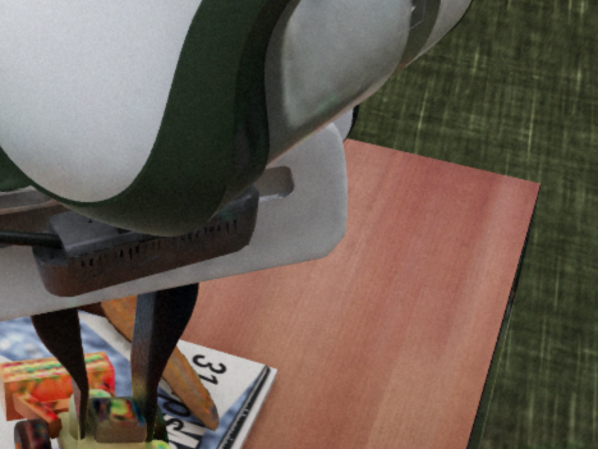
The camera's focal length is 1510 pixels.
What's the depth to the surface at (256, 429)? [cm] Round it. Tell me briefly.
Depth: 88 centimetres.
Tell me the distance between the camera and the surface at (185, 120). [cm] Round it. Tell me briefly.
About 39 centimetres.
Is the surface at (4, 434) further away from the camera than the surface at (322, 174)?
Yep.
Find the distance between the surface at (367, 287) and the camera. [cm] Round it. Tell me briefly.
About 100 centimetres.
